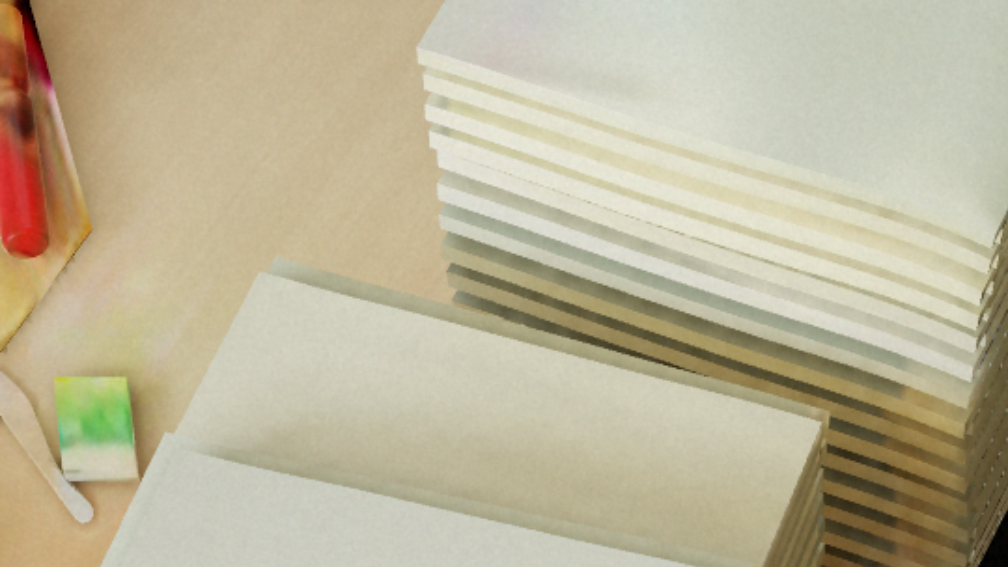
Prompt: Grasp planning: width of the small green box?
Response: about 0.05 m

